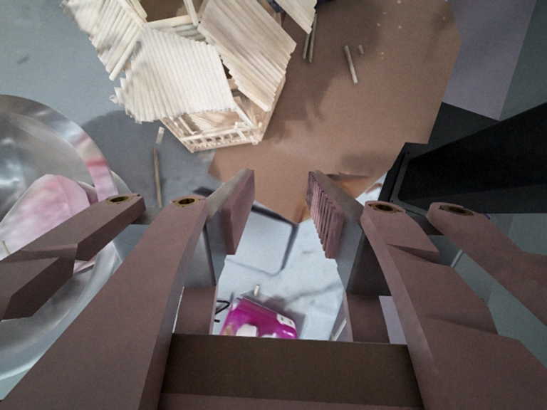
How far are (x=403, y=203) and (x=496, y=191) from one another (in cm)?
22.2

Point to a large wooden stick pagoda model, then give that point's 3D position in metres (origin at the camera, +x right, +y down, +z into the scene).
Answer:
(213, 63), at (-0.051, -0.119, 0.144)

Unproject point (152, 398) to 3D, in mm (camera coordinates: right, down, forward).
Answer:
(-10, 16, 14)

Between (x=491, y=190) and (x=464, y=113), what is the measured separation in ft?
1.392

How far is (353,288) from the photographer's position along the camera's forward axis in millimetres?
50

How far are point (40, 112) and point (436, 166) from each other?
26.42 inches

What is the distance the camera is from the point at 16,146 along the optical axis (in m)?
0.207

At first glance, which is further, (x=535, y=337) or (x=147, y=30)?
(x=535, y=337)

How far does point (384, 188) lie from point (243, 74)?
0.534 m

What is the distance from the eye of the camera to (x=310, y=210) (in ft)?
0.313

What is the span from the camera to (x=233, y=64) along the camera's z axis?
15.1 centimetres

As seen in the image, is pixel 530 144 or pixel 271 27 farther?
pixel 530 144

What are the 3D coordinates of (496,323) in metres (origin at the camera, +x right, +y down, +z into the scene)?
(1.057, 0.561, 0.809)

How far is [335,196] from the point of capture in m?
0.066

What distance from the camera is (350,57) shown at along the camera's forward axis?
0.268m

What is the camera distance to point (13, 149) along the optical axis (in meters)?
0.208

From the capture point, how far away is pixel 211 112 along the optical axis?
10.11 inches

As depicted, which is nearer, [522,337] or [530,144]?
[530,144]
